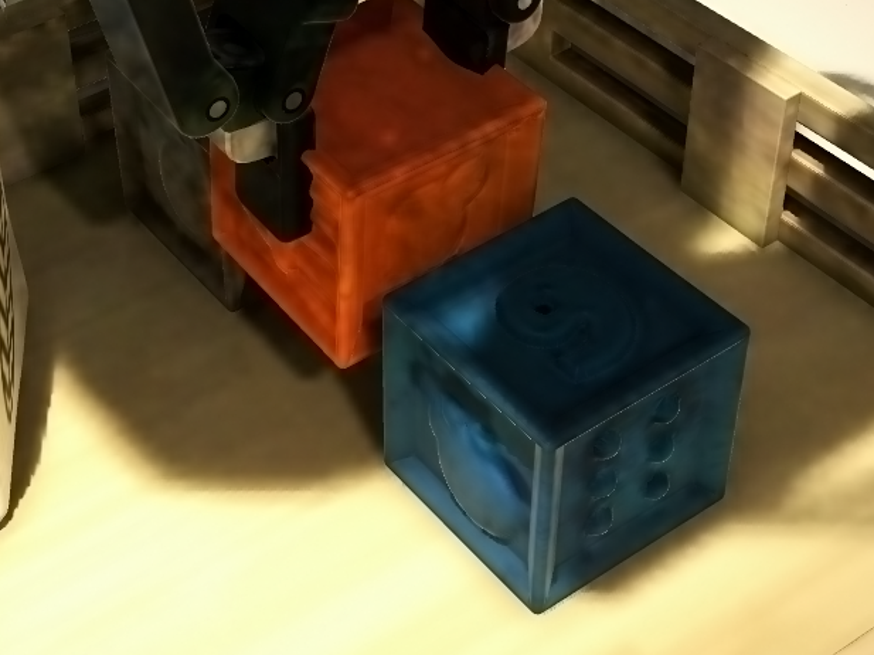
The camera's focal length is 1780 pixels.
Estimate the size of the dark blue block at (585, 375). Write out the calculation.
True size ≈ 8.1 cm
Opposite edges: (408, 488), (710, 297)
Size in the image = √((710 - 408)² + (488 - 297)²) = 357 px
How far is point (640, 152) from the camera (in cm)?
49.4
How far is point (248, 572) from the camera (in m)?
0.390
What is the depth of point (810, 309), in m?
0.441
